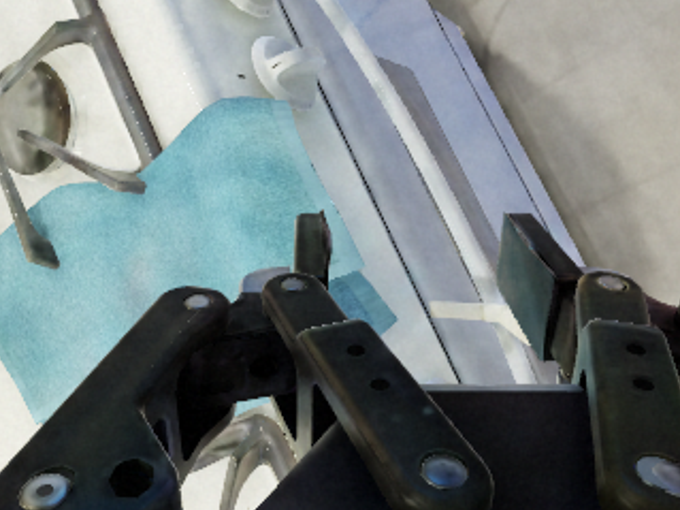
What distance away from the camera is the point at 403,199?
0.537m

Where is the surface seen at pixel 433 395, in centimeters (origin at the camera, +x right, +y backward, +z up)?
(1.4, -10.1, -2.2)

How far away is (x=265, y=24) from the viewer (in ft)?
1.490

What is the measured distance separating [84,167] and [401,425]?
0.361m

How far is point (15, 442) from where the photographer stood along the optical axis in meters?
0.498

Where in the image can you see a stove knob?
(282,75)

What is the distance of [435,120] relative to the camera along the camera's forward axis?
71.0cm

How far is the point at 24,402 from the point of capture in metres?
0.488

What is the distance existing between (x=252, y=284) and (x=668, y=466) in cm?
8.4

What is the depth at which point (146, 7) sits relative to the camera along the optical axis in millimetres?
396

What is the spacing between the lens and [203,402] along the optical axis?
121 mm

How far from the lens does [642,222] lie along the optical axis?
1.112 m

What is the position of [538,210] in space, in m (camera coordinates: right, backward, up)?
(0.279, -0.927, 0.065)
